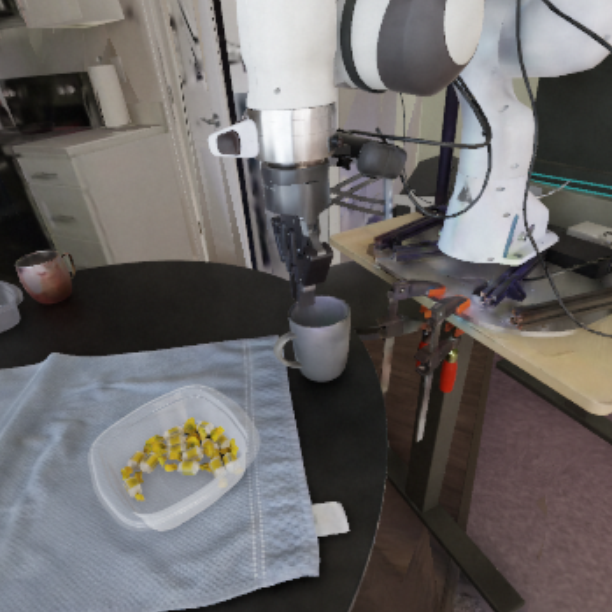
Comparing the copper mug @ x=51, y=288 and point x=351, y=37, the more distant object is the copper mug @ x=51, y=288.
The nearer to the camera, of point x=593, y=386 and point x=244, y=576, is point x=244, y=576.
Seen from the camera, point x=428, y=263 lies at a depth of thirty-three inches.
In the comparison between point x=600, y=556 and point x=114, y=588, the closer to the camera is point x=114, y=588.
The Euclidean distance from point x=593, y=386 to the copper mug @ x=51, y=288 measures thirty-nine inches.
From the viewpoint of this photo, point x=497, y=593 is thirty-eight inches away.
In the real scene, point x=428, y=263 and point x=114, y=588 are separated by twenty-nine inches, point to point.
